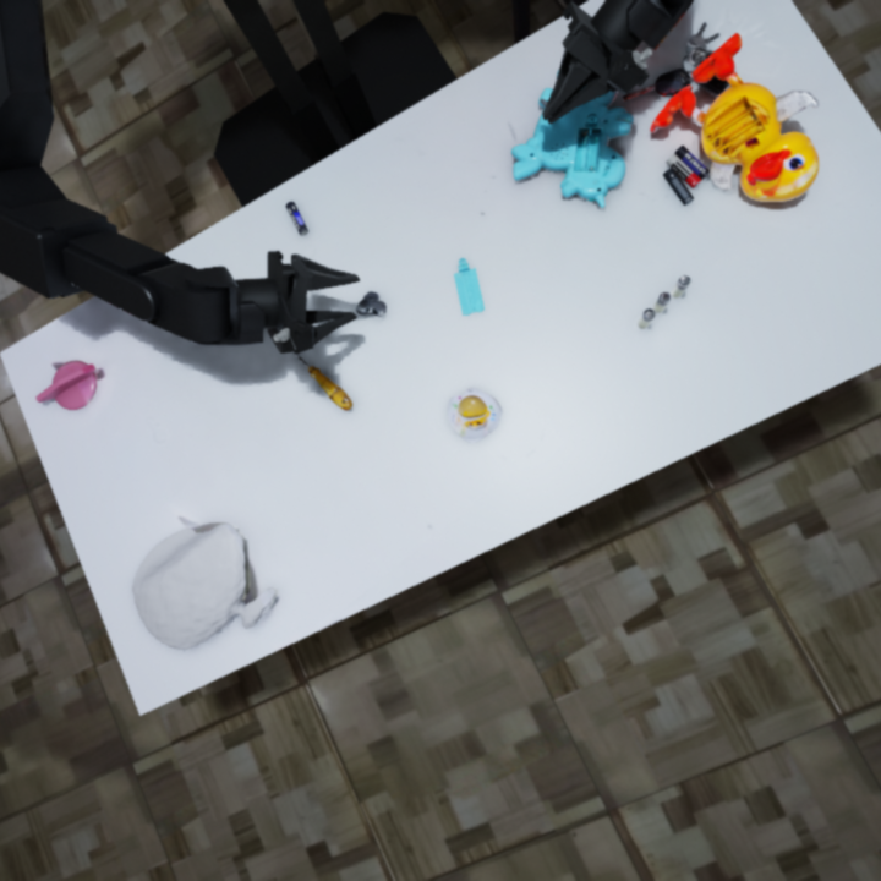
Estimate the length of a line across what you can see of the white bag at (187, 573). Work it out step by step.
Actual span ~ 15.5 cm
Edges: (165, 538), (222, 627)
Apparent span = sqrt((222 - 165)**2 + (627 - 538)**2) = 106 px
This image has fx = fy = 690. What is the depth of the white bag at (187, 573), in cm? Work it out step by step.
Distance = focal length * actual span / apparent span = 690 * 15.5 / 106 = 100.9 cm
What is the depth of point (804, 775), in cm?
160.1
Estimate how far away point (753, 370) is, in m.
0.846
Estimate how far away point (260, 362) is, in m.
0.987
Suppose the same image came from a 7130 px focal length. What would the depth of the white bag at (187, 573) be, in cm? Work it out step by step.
Distance = focal length * actual span / apparent span = 7130 * 15.5 / 106 = 1042.6 cm
